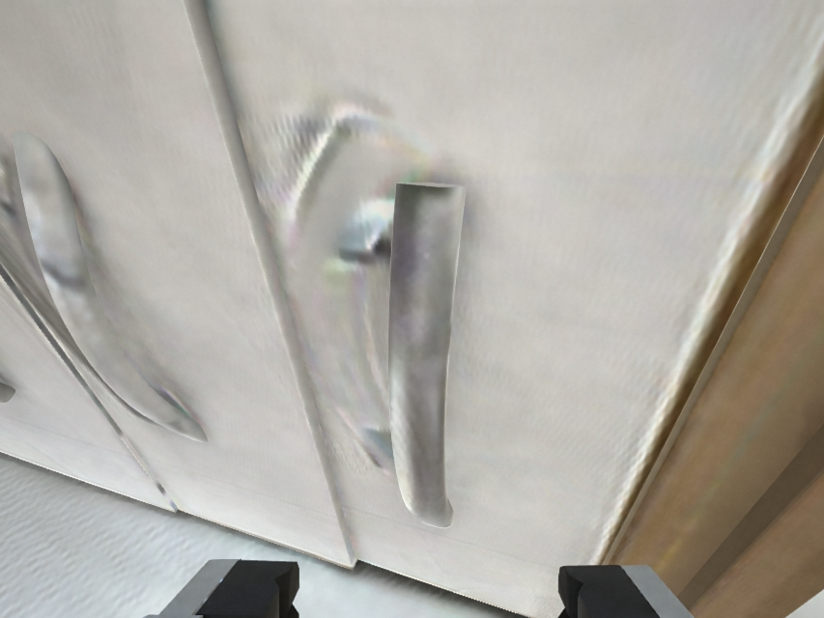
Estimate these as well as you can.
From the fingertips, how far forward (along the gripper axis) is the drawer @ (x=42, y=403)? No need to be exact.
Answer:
20 cm in the pointing direction.
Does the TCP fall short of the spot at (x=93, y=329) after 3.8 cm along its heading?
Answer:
Yes.
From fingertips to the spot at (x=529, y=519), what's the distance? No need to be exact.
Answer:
About 15 cm straight-line.
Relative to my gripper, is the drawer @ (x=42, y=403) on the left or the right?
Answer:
Easy: left.
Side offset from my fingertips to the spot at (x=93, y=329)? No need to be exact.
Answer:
From here, 13 cm to the left.
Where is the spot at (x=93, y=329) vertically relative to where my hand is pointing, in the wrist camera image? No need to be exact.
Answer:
Shift 4 cm up to line up.
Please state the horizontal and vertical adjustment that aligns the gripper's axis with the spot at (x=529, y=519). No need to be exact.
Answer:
Move 5 cm to the right and 4 cm down.
